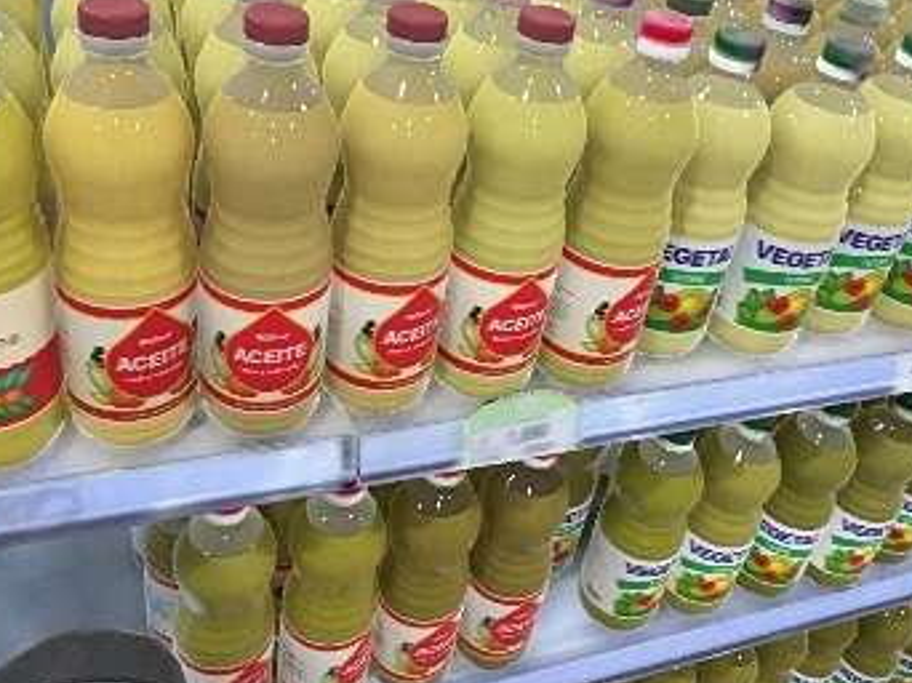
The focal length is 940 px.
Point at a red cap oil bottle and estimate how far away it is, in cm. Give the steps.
Location: (286, 148)
Edge pixels: (205, 220), (327, 220)
Apparent size = 327 - 205 = 122 px
Actual size ~ 6.8 cm
Distance from the camera = focal length * actual size / apparent size = 940 * 6.8 / 122 = 52.4 cm
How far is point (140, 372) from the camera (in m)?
0.54
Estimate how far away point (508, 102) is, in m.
0.55
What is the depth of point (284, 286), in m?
0.53
